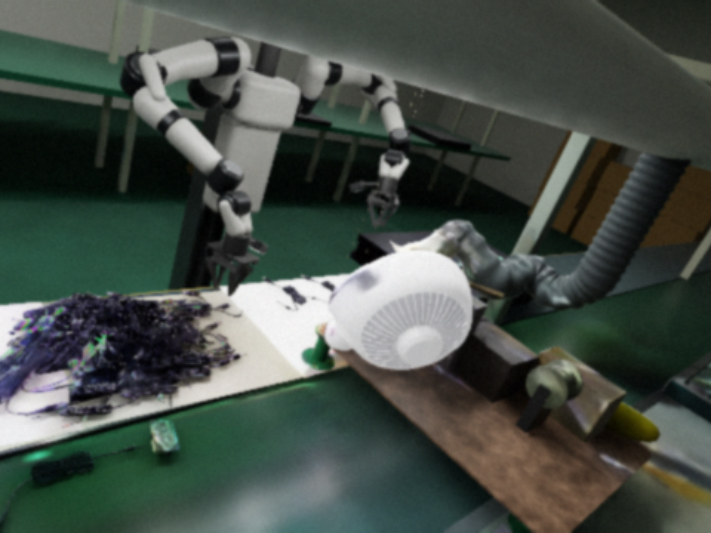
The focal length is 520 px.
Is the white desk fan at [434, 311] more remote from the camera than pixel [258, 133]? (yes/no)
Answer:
no
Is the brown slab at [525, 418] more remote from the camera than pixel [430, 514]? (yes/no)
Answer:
yes
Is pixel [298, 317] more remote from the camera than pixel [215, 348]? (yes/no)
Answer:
yes
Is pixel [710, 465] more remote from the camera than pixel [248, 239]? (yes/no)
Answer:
yes
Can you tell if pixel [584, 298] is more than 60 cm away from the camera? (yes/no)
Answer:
yes
